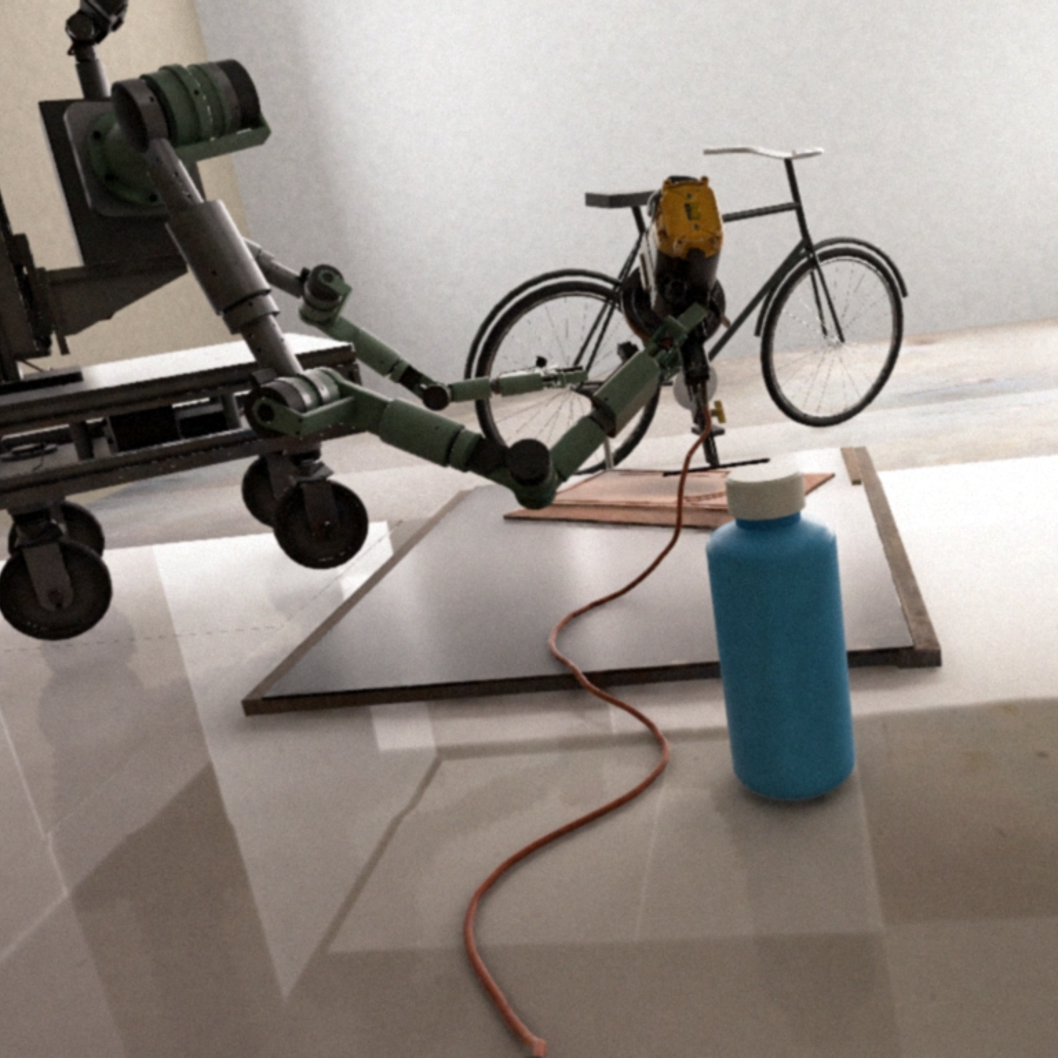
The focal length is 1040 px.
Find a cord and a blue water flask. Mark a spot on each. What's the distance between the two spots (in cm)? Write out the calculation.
Cord: pixel (531, 1042), depth ≈ 65.0 cm
Blue water flask: pixel (795, 612), depth ≈ 85.5 cm
Gap in the image plane ≈ 31.7 cm
Depth gap = 85.5 − 65.0 = 20.5 cm
Straight-line distance = √(gap in the image plane² + depth gap²) = √(31.7² + 20.5²) = 37.8 cm
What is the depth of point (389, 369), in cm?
219.9
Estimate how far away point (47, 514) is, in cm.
149.9
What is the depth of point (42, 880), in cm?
95.4
